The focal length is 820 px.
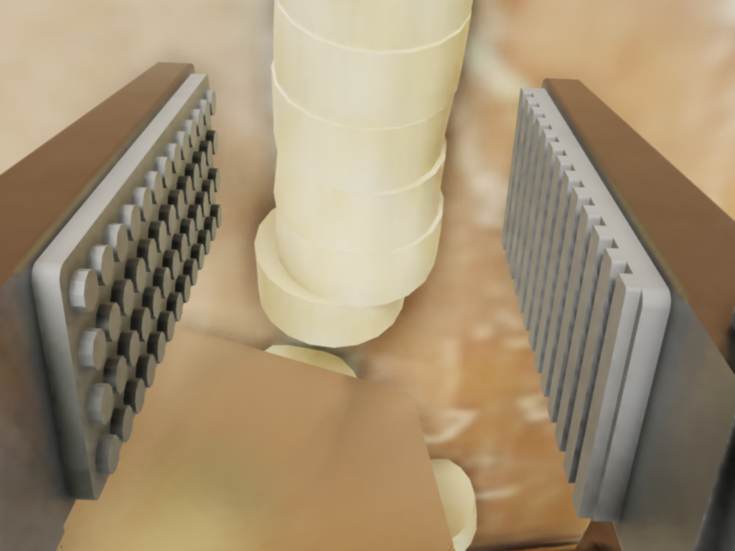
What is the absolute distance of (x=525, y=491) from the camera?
0.730 feet

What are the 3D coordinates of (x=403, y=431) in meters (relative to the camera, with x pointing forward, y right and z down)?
(0.164, 0.007, 0.031)

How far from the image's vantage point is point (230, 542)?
0.13 metres

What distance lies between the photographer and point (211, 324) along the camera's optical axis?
0.16 m

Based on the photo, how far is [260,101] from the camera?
0.12 metres

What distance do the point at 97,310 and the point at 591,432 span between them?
40 mm

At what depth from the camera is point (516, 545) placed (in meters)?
0.25

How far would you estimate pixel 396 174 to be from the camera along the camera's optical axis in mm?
108

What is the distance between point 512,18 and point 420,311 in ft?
0.21

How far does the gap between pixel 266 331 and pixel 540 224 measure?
89 mm

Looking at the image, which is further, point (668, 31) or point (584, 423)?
point (668, 31)

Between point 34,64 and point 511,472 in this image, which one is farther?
point 511,472

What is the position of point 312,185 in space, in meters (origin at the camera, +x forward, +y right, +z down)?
(0.110, -0.007, -0.012)

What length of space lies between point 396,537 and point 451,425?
0.05 meters

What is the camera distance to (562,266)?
0.08 meters

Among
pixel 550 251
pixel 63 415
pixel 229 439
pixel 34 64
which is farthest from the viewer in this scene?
pixel 229 439

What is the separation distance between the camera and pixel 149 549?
0.12 m
